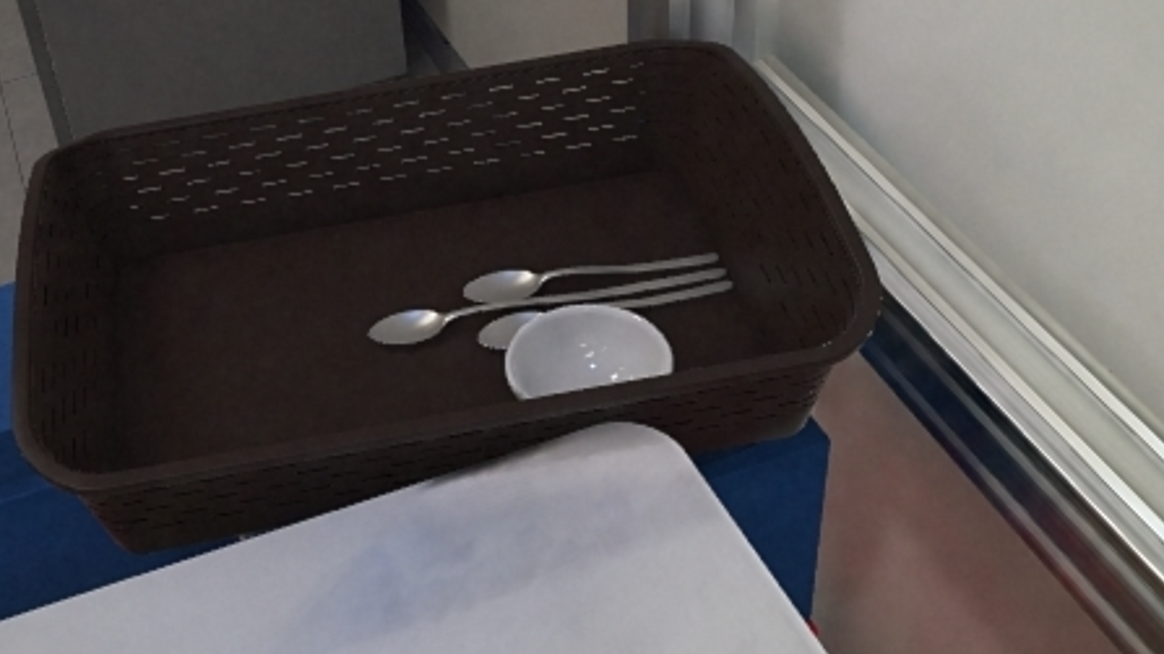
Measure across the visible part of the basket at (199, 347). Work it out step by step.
Real span ≈ 41.1 cm
Edges: (10, 363), (848, 210)
Span in the image = √((848 - 10)² + (363 - 210)²) = 852 px
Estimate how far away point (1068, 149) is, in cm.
71.8
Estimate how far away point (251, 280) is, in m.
0.87
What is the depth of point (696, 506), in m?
0.64
